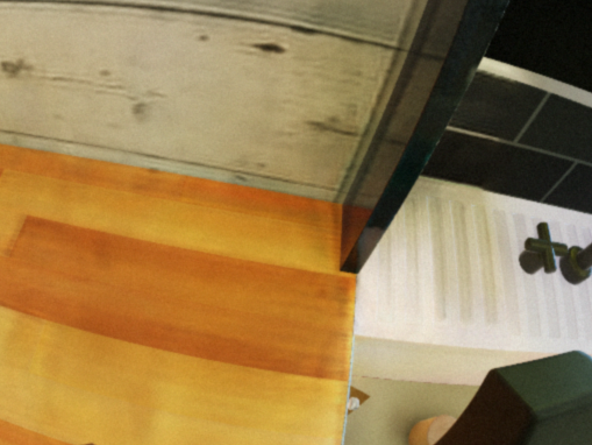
The surface at <349, 125> to the surface at <23, 166>, how far? Reply in plain English.
20.5 centimetres
The surface at <262, 133> is how far from the camera? Reply in plain English.
23.4 centimetres.
What's the z-distance of the surface at <349, 125> from the camera? Reply in plain English.
Somewhere near 22.4 centimetres.
Say the depth of the surface at <243, 167>. Reply in plain English.
About 26.0 centimetres from the camera.
Estimate depth: the surface at <343, 169>. Reply in plain English.
25.4 centimetres, roughly.
